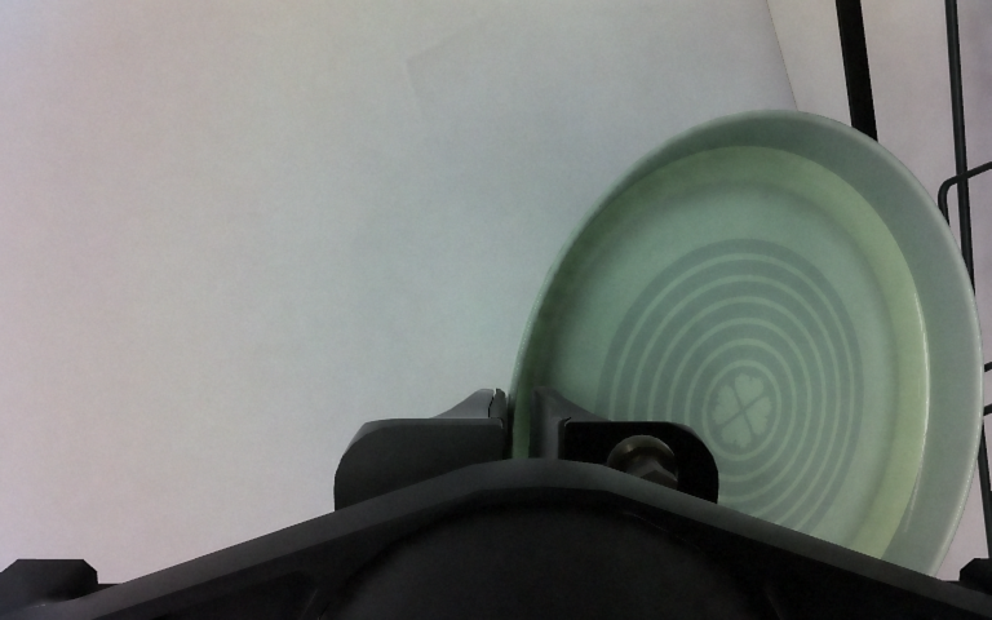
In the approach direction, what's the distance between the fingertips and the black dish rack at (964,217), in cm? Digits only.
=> 10.9
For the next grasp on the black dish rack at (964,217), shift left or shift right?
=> right
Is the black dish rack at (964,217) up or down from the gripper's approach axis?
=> up
